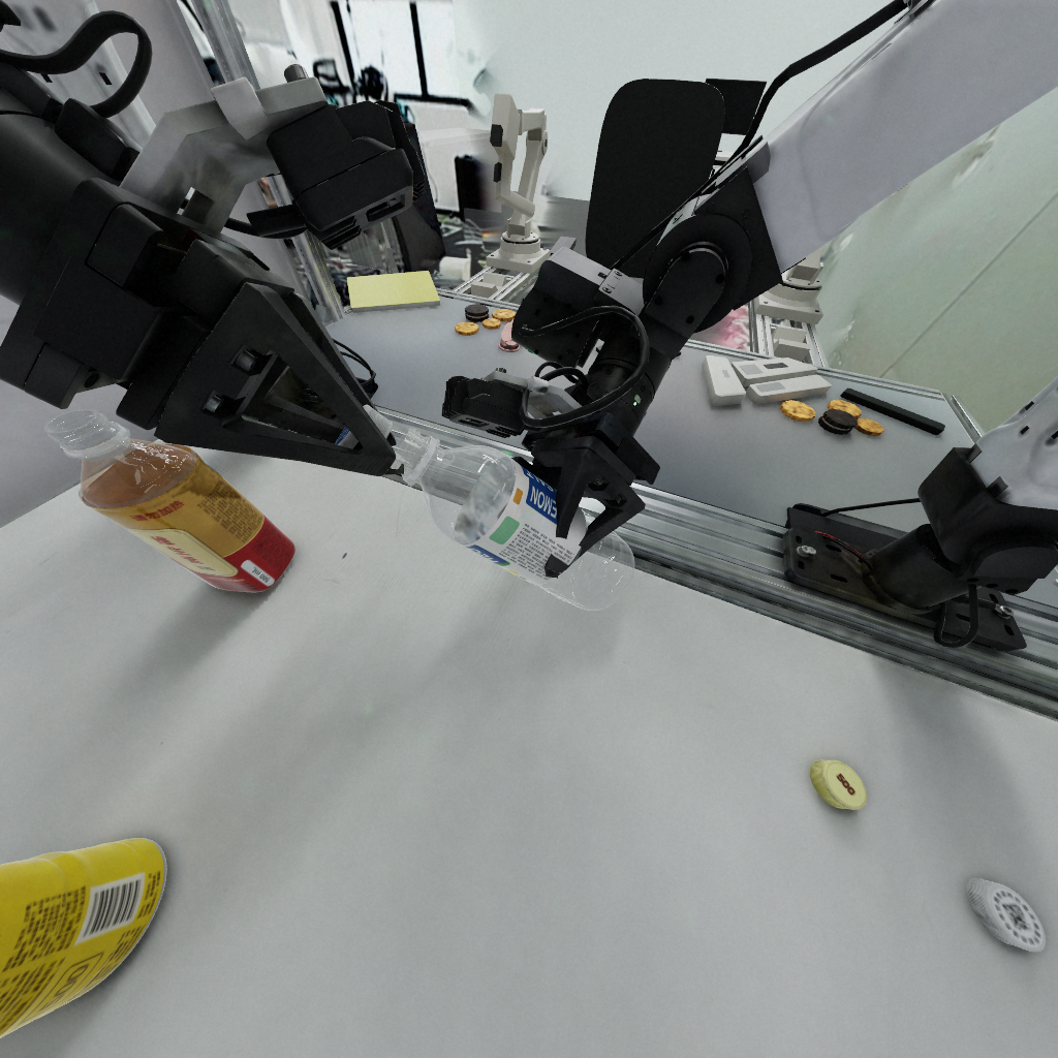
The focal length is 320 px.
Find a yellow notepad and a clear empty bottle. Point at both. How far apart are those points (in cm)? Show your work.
Yellow notepad: pixel (374, 293), depth ≈ 73.8 cm
Clear empty bottle: pixel (493, 486), depth ≈ 18.2 cm
Gap in the image plane ≈ 61.4 cm
Depth gap = 73.8 − 18.2 = 55.6 cm
Distance = √(gap in the image plane² + depth gap²) = √(61.4² + 55.6²) = 82.8 cm
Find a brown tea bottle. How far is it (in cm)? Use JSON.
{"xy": [126, 486], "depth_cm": 21.7}
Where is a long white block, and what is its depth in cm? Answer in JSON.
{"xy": [812, 383], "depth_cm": 55.7}
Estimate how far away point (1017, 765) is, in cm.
26.7
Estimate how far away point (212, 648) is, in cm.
29.7
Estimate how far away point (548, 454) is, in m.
0.234
